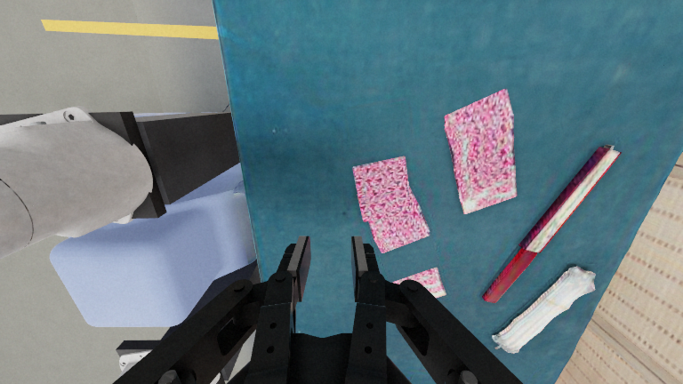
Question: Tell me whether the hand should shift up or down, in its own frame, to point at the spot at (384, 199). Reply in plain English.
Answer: To aim directly at the spot at (384, 199), the end effector must shift, in its own frame, down.

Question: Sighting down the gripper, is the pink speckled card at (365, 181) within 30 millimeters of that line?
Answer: Nope.

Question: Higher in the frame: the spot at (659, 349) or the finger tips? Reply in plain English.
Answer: The finger tips are higher in the frame.

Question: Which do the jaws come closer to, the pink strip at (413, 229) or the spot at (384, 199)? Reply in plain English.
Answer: Weighing the pink strip at (413, 229) against the spot at (384, 199), the one closer to the hand is the spot at (384, 199).

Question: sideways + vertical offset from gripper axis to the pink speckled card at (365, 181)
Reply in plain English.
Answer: The alignment correction needed for the pink speckled card at (365, 181) in the gripper frame is 47 millimeters to the right and 28 millimeters down.

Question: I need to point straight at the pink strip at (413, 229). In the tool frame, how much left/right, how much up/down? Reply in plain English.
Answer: The in-plane displacement from the gripper axis to the pink strip at (413, 229) amounts to 139 millimeters to the right and 120 millimeters down.

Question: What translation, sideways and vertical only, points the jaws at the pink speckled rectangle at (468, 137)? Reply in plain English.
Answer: Centering the claw on the pink speckled rectangle at (468, 137) means moving it 203 millimeters to the right and 45 millimeters up.

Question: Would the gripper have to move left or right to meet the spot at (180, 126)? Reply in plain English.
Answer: The spot at (180, 126) is positioned to the gripper's left.

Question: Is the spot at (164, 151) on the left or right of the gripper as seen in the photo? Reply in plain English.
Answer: To line up with the spot at (164, 151), the gripper must shift left.

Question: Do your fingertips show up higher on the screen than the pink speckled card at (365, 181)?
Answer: Nope.

